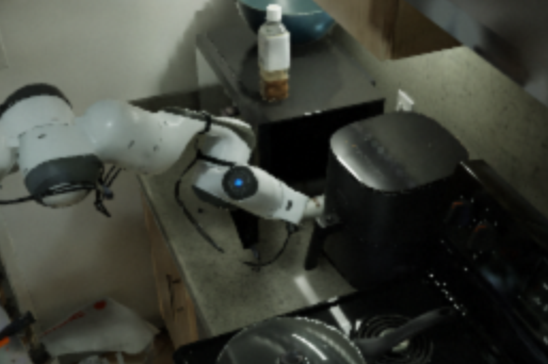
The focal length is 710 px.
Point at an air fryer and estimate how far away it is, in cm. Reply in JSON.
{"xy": [359, 262], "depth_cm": 149.3}
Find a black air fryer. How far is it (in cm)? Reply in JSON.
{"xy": [397, 175], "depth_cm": 139.3}
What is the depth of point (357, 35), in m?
1.184
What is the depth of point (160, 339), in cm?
253.6
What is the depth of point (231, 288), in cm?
155.7
